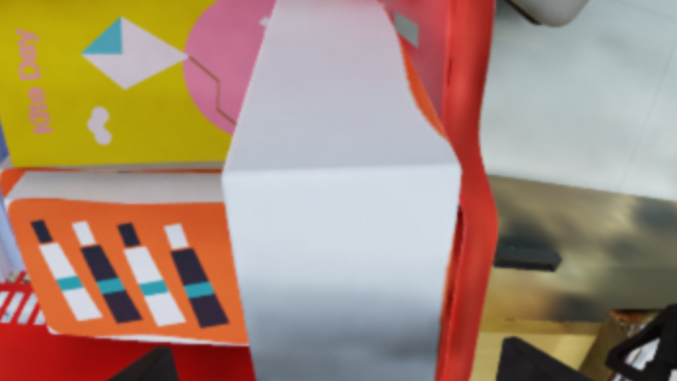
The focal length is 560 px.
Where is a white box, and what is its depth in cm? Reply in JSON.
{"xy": [323, 341], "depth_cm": 9.7}
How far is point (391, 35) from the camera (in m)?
0.140
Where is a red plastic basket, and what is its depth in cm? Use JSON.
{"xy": [16, 352], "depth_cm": 35.5}
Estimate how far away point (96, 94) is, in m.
0.290
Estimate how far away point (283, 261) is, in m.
0.087
